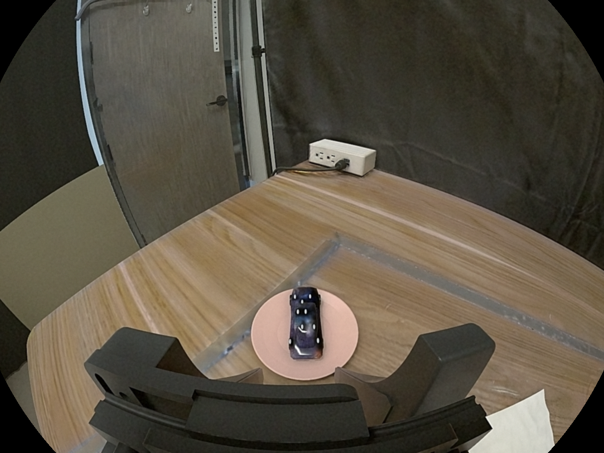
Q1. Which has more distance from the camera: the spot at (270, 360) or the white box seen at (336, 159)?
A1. The white box seen at (336, 159).

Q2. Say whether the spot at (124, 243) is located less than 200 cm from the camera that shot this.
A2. Yes.

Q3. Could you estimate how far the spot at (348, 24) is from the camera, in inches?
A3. 13.4 in.

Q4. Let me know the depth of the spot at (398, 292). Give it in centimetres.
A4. 23.1 cm.

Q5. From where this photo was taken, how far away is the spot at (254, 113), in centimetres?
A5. 162.5 cm.

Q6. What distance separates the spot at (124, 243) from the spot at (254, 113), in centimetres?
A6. 132.8 cm.

